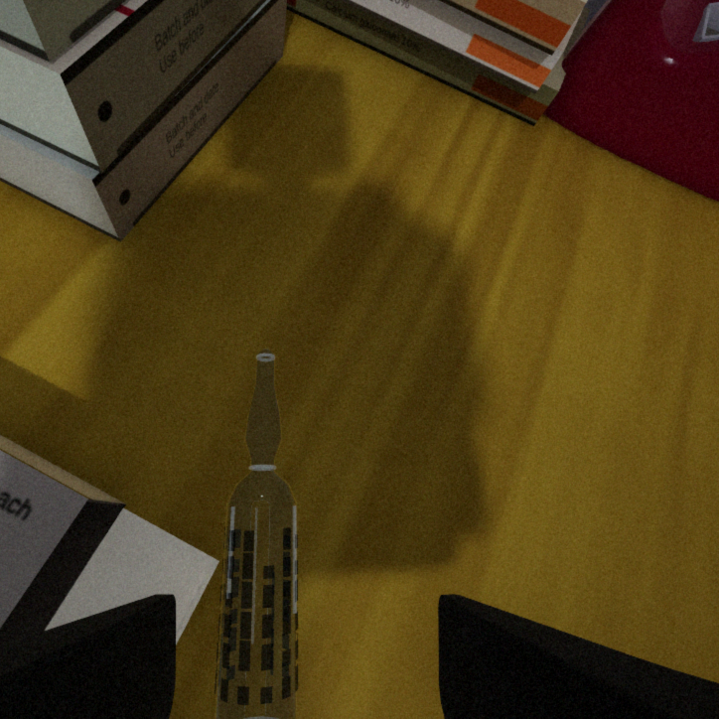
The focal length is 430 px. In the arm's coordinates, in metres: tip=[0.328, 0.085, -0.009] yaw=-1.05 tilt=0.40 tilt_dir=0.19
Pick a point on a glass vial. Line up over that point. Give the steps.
Glass vial: at (263, 540)
Where the gripper would land: (287, 601)
Offset right in the picture ≈ -0.006 m
Offset up in the picture ≈ 0.012 m
Picture right, in the arm's axes = (cos(yaw), sin(yaw)) = (cos(-1.05), sin(-1.05)) = (0.498, -0.867)
Picture up, in the arm's axes = (-sin(yaw), cos(yaw)) = (0.867, 0.498)
Move = offset right × picture right + offset up × picture up = -0.006 × (0.498, -0.867) + 0.012 × (0.867, 0.498) = (0.007, 0.011) m
Goal = tip + move = (0.328, 0.085) + (0.007, 0.011) = (0.335, 0.096) m
Length of the move = √(0.007² + 0.011²) = 0.013 m
Lined up before the move (within 0.02 m)? 0.013 < 0.02, so yes
